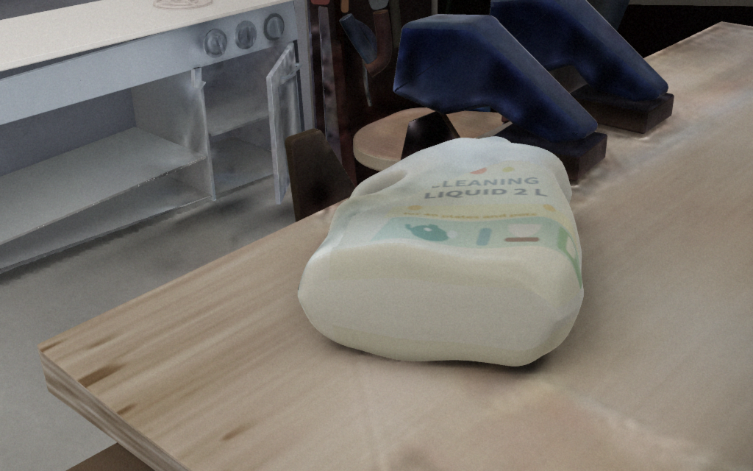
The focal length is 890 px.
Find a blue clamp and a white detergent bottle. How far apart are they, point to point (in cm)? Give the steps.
Blue clamp: pixel (429, 55), depth ~ 30.0 cm
White detergent bottle: pixel (399, 287), depth ~ 19.4 cm
Offset in the image plane ~ 7.3 cm
Depth offset = 30.0 - 19.4 = 10.6 cm
Distance = sqrt(offset in the image plane**2 + depth offset**2) = sqrt(7.3**2 + 10.6**2) = 12.9 cm
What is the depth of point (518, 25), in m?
0.337
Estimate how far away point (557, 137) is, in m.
0.285
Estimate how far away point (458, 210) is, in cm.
20.8
